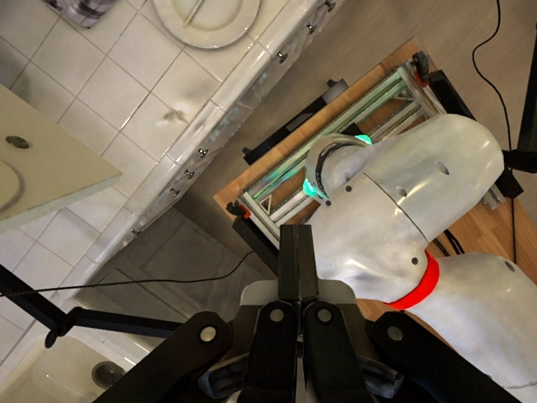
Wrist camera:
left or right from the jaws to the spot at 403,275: Right
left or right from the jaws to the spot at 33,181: Left
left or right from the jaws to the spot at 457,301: Right
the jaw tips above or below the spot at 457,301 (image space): Above
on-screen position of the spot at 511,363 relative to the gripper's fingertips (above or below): Below
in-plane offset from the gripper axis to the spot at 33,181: 0.119 m to the left, 0.019 m up
